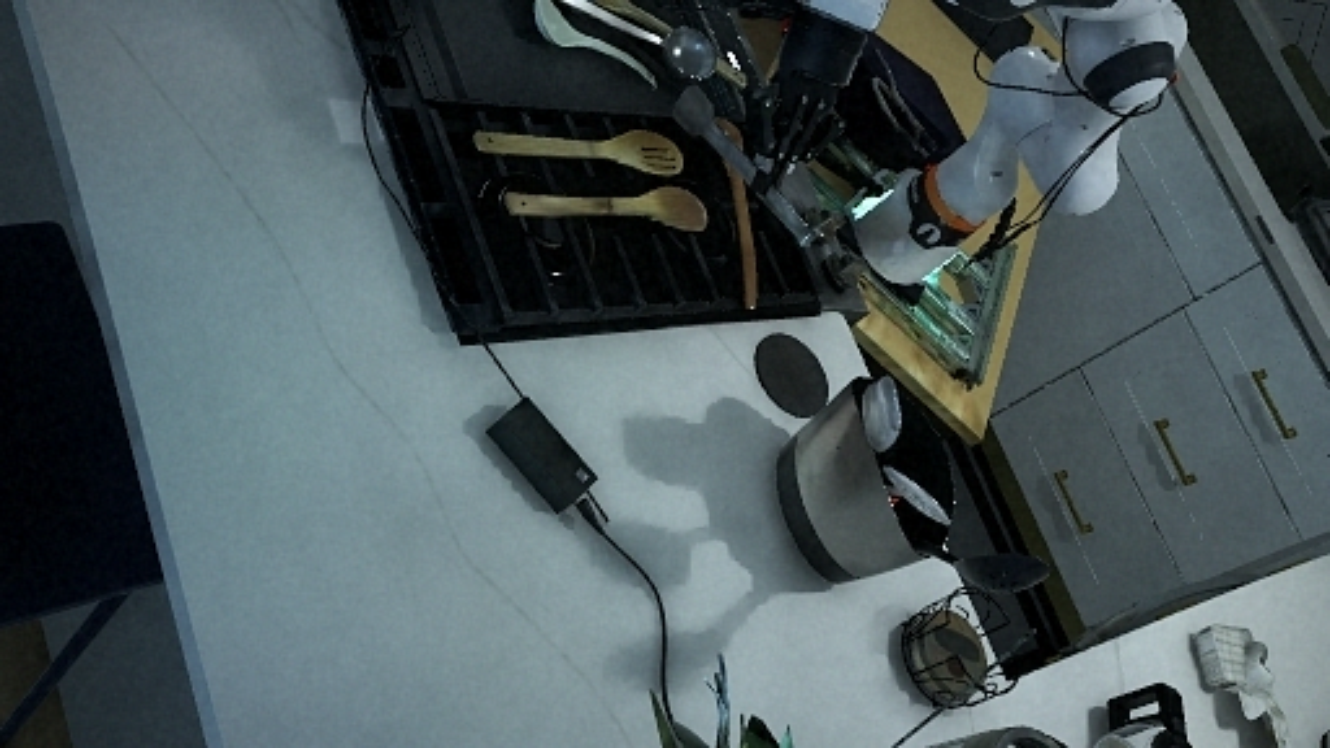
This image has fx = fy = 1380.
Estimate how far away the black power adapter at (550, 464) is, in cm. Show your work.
Actual size ≈ 10.9 cm
Opposite edges: (505, 412), (579, 497)
Size in the image = √((579 − 505)² + (497 − 412)²) = 113 px
Depth = focal length × actual size ÷ size in the image = 1380 × 10.9 ÷ 113 = 133.1 cm
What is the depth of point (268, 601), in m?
1.141
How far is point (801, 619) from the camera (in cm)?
148.7
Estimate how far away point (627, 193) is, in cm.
166.8
